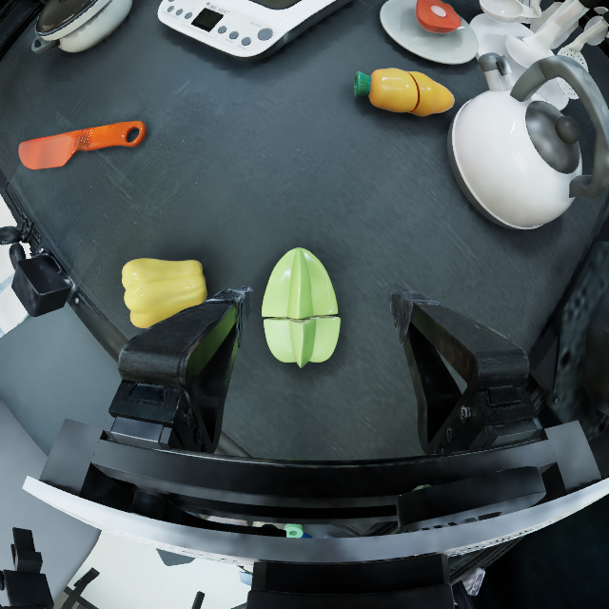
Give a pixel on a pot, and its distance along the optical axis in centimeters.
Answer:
[92,30], 17.4 centimeters

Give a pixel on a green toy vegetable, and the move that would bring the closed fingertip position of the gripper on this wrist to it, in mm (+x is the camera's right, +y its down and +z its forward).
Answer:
(307, 282), offset (-6, -6, 44)

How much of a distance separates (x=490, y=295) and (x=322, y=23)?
29.2cm

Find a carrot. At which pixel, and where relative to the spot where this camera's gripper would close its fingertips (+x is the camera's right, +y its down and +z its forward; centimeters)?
[395,94], offset (5.8, -14.5, 3.1)

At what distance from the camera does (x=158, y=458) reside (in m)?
0.060

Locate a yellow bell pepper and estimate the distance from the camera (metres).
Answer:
(151, 296), 0.179 metres

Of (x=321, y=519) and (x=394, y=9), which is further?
(x=394, y=9)

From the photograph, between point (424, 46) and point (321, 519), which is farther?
point (424, 46)

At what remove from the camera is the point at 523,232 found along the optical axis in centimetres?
22.0

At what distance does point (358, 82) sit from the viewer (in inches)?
7.23

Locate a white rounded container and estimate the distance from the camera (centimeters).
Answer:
(531, 197), 16.6 centimeters

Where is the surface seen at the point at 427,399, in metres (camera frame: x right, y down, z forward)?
(0.046, 0.036, 0.106)

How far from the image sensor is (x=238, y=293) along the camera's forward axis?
0.128m

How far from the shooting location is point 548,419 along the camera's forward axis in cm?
23.9

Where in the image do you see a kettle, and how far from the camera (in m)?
(564, 146), 0.135 m

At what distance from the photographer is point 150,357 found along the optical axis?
0.241 ft

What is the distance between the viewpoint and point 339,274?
22.6cm

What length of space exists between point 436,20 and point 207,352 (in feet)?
1.049

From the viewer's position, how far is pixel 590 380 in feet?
0.598

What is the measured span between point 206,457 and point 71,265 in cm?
26.3

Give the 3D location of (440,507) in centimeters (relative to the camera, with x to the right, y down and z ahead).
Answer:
(2.4, 3.6, 4.3)

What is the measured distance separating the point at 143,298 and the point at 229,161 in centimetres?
12.4
